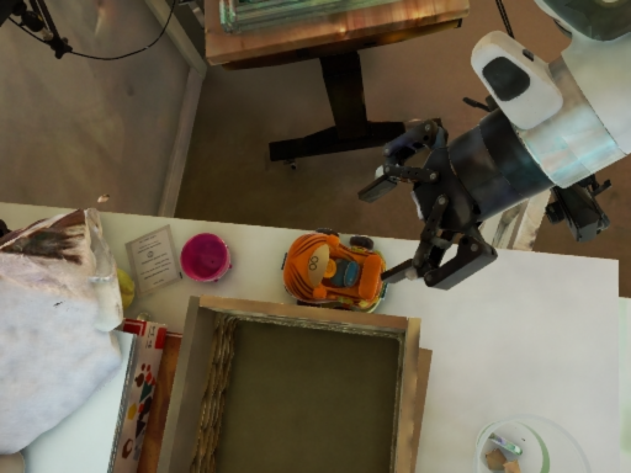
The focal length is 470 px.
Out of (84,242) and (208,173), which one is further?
(208,173)

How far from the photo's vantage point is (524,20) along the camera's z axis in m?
1.832

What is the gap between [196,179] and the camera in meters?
1.860

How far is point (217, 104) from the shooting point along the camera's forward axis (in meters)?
1.937

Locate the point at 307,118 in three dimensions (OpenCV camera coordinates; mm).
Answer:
(-31, -462, 1858)

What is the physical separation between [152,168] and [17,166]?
0.595 meters

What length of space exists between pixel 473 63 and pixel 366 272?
0.243 metres

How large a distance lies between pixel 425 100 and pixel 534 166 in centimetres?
155.5

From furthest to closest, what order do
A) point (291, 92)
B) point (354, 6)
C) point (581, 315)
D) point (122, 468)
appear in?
point (291, 92), point (354, 6), point (581, 315), point (122, 468)

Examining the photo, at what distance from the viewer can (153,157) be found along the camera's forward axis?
1678 millimetres

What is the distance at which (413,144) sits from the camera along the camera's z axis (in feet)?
1.498

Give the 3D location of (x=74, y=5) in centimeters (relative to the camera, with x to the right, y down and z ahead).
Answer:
(-62.4, -59.9, 122.6)

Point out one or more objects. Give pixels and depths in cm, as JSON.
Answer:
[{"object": "flat grey rectangle", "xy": [144, 260], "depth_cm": 61.3}, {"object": "orange toy car", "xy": [358, 269], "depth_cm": 51.6}, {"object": "pink cup", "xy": [208, 251], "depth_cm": 60.2}]

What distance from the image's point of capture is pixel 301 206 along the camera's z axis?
1.766 meters

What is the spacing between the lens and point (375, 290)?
0.500 metres

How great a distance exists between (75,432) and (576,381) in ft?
1.678

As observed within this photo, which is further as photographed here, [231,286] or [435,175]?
[231,286]

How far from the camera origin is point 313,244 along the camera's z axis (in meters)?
0.527
